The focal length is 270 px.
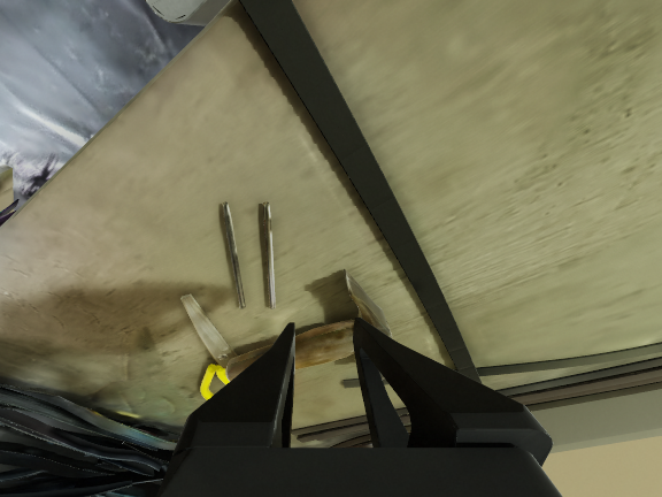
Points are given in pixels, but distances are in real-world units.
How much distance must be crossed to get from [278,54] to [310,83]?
0.058 feet

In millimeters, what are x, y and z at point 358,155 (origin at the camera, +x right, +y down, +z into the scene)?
(12, -48, 146)

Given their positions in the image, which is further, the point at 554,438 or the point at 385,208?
the point at 554,438

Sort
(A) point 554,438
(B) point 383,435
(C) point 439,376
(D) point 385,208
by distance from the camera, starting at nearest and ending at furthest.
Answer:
(C) point 439,376 → (B) point 383,435 → (D) point 385,208 → (A) point 554,438

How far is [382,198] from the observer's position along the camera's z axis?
0.16m

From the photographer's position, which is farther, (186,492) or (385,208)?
(385,208)

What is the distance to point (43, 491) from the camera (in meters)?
0.27

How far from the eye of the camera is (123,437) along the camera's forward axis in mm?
296

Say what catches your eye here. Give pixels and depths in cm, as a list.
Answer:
- black strip (348,138): 14.0 cm
- thin metal rod (271,290): 20.1 cm
- scissors (214,346): 23.8 cm

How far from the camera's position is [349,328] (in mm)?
222

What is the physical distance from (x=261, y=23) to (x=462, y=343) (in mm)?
279

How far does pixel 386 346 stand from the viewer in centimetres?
9.4

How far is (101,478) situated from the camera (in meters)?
0.31

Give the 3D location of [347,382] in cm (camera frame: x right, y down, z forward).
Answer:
(1.4, 14.7, 30.4)

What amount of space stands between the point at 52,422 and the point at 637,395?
73.0 cm

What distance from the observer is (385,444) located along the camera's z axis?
0.323 feet

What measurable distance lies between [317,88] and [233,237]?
98 mm

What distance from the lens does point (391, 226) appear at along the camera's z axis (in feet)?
0.58
